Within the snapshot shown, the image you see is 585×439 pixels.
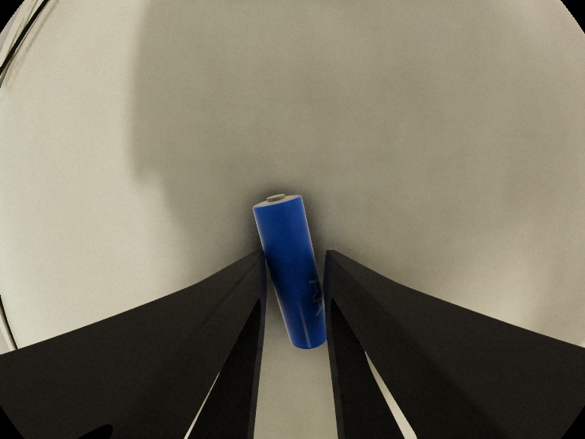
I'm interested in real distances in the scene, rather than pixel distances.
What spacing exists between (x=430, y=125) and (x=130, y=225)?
0.375 feet

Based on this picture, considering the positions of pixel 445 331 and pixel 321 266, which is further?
pixel 321 266

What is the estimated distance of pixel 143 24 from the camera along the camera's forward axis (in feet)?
0.193

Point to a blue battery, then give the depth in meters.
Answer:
(293, 289), 0.065 meters

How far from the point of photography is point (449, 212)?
0.239 ft

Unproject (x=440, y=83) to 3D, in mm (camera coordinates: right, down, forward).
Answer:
(52, -47, 62)

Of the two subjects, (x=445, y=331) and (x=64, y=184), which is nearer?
(x=445, y=331)

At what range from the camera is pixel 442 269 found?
0.078 metres

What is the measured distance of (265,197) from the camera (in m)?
0.074

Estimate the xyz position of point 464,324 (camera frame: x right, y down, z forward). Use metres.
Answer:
(0.019, 0.012, 0.020)

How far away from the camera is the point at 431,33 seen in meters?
0.058

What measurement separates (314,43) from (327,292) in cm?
7.6

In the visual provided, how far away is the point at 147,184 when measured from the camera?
7.4cm

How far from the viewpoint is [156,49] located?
6.2cm

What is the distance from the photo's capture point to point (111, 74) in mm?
64
